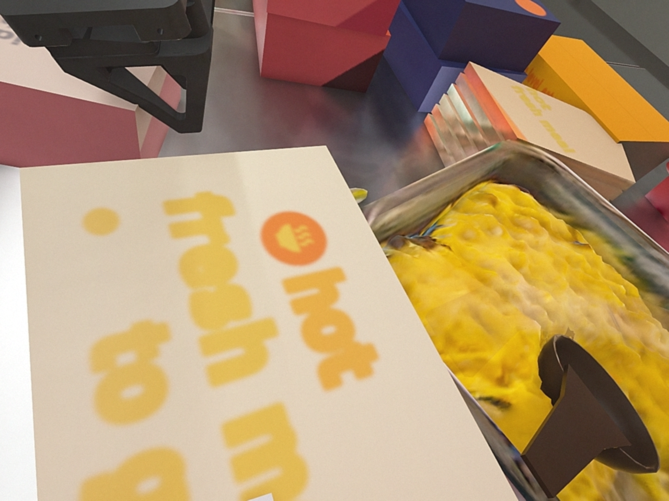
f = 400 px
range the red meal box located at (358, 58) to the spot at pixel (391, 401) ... 33.6cm
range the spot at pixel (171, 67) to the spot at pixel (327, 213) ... 10.1cm
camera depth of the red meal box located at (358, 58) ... 36.8cm
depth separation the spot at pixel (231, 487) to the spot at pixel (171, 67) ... 8.3cm
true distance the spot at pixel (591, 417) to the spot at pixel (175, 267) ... 20.0cm
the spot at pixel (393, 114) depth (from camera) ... 39.5cm
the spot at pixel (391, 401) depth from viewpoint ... 11.7cm
